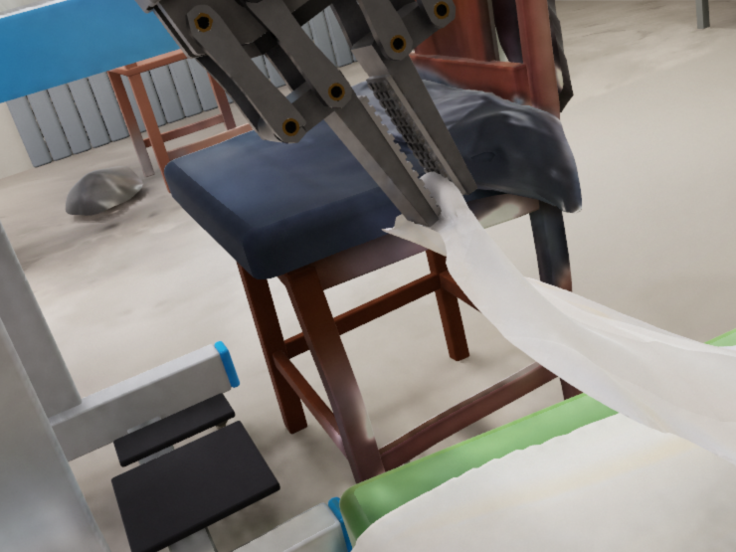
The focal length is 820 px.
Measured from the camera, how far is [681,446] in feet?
1.736

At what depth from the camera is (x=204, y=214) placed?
102.5 cm

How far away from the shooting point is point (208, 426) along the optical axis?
136.2 cm

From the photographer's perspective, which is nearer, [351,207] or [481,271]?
[481,271]

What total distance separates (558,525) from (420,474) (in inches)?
5.36

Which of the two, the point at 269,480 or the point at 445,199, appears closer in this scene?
the point at 445,199

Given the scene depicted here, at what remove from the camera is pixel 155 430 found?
1379 mm

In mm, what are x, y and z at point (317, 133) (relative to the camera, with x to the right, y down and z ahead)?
(-73, -206, 1183)

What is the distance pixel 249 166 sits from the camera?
111.4 cm

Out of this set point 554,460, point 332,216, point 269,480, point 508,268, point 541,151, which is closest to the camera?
point 508,268

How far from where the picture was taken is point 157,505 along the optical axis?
118.6 centimetres

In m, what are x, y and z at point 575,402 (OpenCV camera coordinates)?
(0.163, 0.099, 0.641)

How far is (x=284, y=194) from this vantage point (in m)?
0.967

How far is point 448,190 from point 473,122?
68.8 cm

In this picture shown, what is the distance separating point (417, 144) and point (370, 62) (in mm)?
36

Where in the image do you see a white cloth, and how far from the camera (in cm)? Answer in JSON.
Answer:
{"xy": [608, 353], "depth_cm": 30.1}

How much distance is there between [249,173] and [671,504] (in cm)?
74.0

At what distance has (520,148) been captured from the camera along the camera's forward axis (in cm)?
95.2
